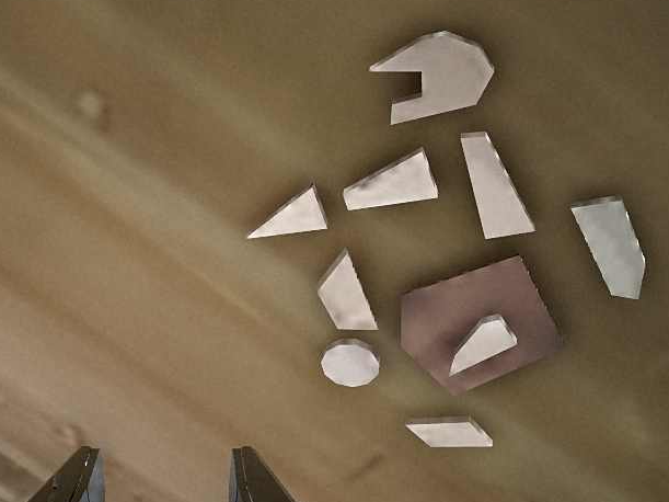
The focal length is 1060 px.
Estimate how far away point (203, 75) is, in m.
0.161
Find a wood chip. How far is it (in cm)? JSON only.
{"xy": [483, 163], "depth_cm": 15.6}
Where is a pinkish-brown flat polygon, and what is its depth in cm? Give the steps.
Location: (491, 294)
Edges: (408, 353), (540, 296)
Apparent size = sqrt((540 - 408)^2 + (353 - 296)^2) = 144 px
True size ≈ 2.4 cm
Depth = focal length * true size / apparent size = 1060 * 2.4 / 144 = 17.7 cm
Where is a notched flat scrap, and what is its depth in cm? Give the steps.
Location: (446, 72)
Edges: (423, 36), (441, 112)
Apparent size = sqrt((441 - 423)^2 + (112 - 36)^2) = 78 px
True size ≈ 1.2 cm
Depth = focal length * true size / apparent size = 1060 * 1.2 / 78 = 16.3 cm
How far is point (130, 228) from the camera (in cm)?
18.0
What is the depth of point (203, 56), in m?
0.160
